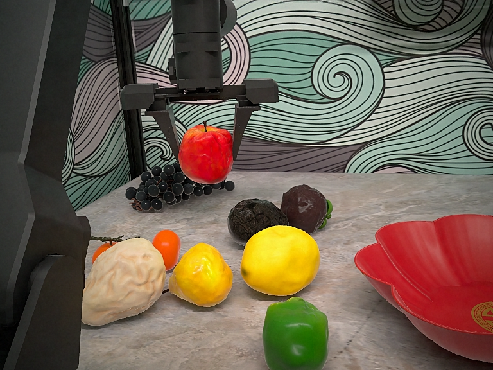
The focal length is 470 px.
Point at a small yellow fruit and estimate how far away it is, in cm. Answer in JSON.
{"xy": [201, 282], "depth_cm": 41.2}
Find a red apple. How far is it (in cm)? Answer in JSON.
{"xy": [214, 154], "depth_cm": 56.9}
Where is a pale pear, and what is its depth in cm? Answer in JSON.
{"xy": [131, 285], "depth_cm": 40.0}
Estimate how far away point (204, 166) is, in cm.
56.9
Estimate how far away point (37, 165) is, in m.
0.237
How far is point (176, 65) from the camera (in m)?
0.557
